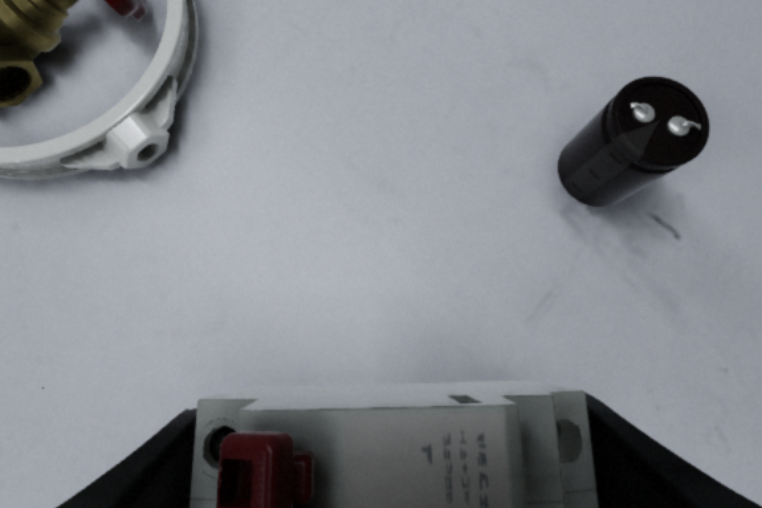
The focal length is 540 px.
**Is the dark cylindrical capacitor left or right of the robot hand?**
right

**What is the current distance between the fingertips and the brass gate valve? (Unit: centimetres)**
about 18.4 cm

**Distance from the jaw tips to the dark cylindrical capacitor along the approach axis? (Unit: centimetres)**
about 6.0 cm

